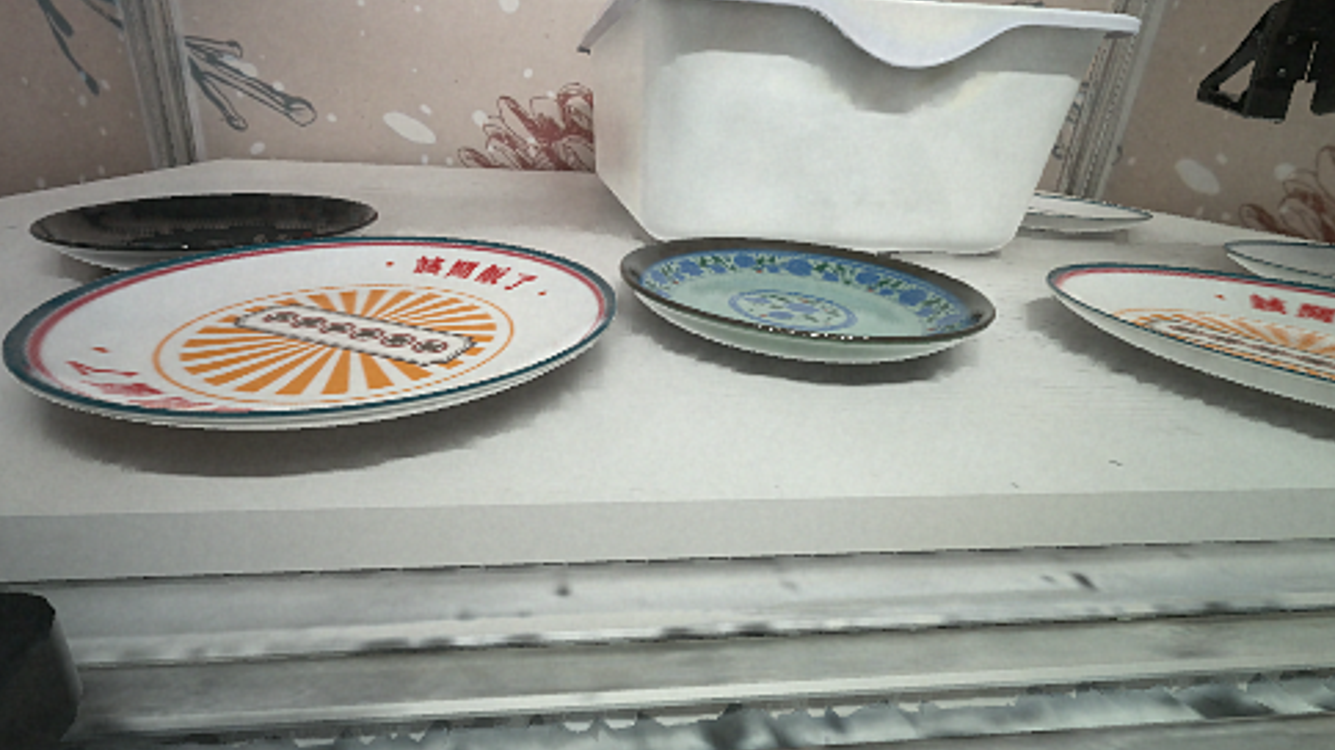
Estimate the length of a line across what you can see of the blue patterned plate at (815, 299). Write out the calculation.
Actual size ≈ 13.2 cm
Edge pixels: (621, 278), (992, 324)
Apparent size = √((992 - 621)² + (324 - 278)²) = 374 px
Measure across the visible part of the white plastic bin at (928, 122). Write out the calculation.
Actual size ≈ 34.0 cm
Edge pixels: (593, 102), (1059, 133)
Apparent size = √((1059 - 593)² + (133 - 102)²) = 467 px
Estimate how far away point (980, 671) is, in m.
0.10
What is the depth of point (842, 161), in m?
0.35
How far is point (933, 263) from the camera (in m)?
0.38
